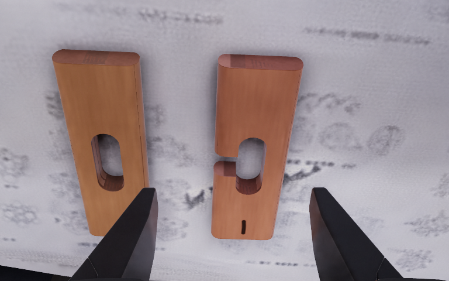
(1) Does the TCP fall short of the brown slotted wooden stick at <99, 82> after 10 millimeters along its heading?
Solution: yes
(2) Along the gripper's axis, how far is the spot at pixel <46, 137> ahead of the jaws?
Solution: 37 millimeters
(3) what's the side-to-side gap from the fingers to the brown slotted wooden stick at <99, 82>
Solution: left 45 millimeters
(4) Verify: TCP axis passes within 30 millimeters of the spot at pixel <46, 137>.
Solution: no
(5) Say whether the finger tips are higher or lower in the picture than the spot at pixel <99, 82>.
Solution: lower
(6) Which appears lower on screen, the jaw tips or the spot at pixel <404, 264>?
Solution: the spot at pixel <404, 264>
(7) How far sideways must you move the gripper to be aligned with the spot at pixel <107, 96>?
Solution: left 43 millimeters
